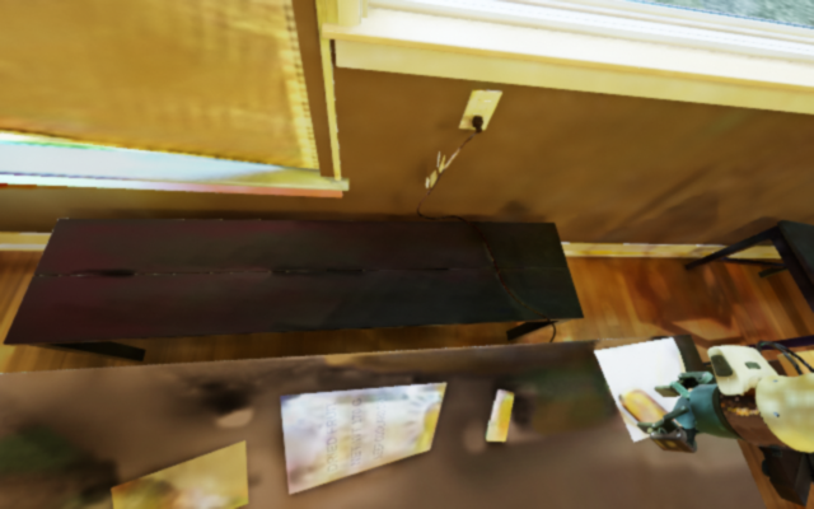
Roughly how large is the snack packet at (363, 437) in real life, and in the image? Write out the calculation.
True size ≈ 24.3 cm
Opposite edges: (284, 444), (434, 431)
Apparent size = √((434 - 284)² + (444 - 431)²) = 151 px
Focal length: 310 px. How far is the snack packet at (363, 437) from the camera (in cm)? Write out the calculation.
Depth = focal length · true size / apparent size = 310 · 24.3 / 151 = 49.9 cm
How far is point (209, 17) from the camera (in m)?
0.590
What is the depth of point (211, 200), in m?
1.087
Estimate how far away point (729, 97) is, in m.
0.777
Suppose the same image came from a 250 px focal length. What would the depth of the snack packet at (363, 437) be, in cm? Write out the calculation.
Depth = focal length · true size / apparent size = 250 · 24.3 / 151 = 40.2 cm
